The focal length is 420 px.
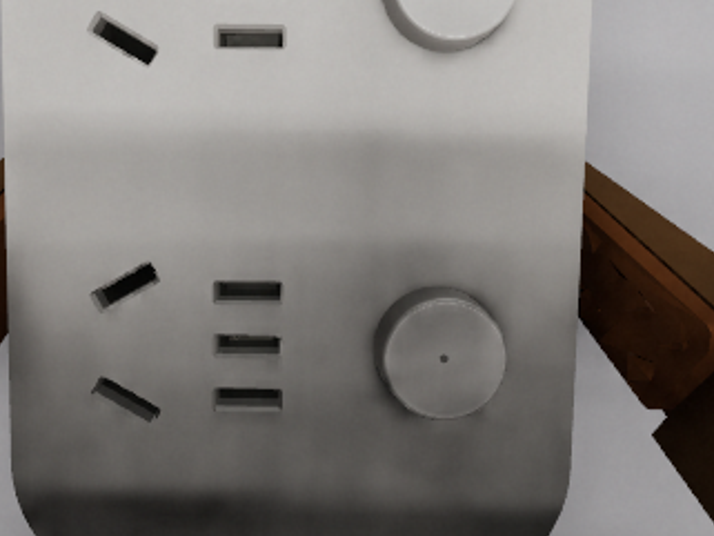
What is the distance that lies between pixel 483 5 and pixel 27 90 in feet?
0.17

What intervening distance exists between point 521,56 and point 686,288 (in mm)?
28

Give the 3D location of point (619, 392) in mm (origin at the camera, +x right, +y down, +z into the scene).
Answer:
(53, 23, 106)

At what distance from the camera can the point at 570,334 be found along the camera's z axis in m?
0.06

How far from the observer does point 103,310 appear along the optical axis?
0.05 metres

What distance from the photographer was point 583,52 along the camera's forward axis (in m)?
0.05

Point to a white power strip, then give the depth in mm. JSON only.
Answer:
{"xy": [219, 161], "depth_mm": 44}

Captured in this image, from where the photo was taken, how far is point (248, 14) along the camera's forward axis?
0.04 metres

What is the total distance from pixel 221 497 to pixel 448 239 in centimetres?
4.1

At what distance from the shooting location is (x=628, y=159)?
93 mm

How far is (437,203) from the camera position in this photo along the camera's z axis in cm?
5.0

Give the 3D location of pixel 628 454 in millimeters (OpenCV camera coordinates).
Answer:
(56, 37, 110)

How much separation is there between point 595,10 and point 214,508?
0.11m

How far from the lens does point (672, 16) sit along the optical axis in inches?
3.43

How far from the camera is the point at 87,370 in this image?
1.89 inches
